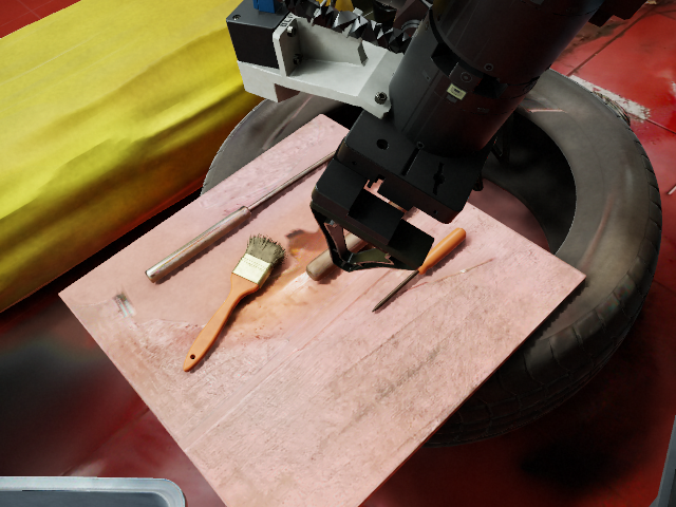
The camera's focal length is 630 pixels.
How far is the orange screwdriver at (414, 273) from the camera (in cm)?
74.7
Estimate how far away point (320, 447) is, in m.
0.609
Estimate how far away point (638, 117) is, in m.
1.148
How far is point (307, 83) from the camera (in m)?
0.313
